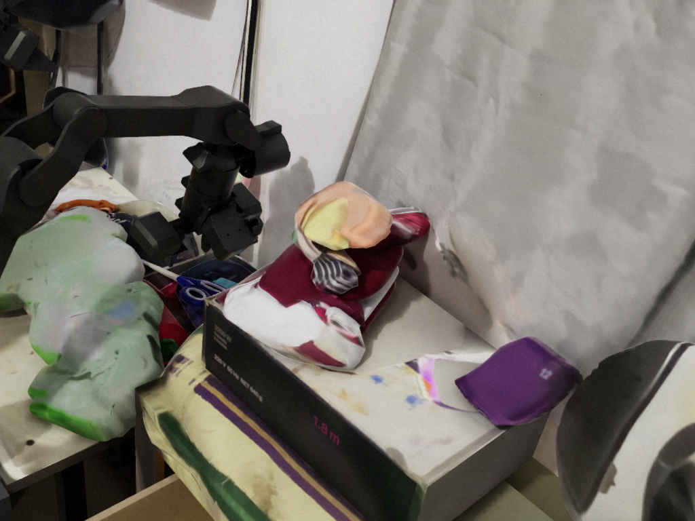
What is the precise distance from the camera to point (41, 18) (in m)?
1.31

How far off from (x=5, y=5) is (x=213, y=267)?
1.607 feet

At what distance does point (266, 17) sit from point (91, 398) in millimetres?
575

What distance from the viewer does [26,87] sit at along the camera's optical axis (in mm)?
1788

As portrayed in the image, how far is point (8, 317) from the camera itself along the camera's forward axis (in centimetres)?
107.7

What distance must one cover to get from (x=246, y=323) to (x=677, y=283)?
43.5cm

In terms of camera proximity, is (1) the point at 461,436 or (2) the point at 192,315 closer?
(1) the point at 461,436

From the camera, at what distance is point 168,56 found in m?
1.26

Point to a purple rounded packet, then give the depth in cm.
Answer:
[505,397], 75.3 cm

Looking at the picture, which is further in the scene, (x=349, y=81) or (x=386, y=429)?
(x=349, y=81)

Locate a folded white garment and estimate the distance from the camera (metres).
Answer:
[282,334], 0.772 metres

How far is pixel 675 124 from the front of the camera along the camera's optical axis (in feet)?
2.12

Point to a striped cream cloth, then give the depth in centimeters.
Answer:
[273,482], 76.7 centimeters

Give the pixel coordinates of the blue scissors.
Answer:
[198, 285]

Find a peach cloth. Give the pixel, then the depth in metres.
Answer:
(372, 222), 0.778 metres

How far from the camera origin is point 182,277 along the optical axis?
110.9 centimetres

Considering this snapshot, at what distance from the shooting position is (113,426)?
2.932ft

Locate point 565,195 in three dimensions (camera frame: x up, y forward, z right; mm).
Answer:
(67, 753, 227)

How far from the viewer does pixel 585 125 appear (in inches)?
28.12

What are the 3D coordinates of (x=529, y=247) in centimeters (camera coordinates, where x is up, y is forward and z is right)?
(1.4, 80.5, 20.3)

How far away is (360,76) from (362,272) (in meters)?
0.28

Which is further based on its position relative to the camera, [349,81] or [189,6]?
[189,6]
